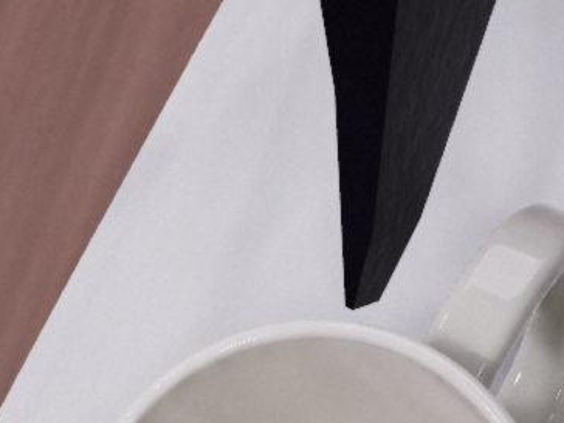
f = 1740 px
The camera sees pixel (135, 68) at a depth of 417 mm.
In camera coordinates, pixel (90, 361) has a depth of 388 mm.
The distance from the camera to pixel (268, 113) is 395 mm.
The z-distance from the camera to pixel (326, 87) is 390 mm.
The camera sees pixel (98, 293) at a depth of 393 mm.
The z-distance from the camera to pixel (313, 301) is 374 mm.
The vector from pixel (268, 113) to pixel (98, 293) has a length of 56 mm.
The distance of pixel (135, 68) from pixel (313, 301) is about 81 mm.
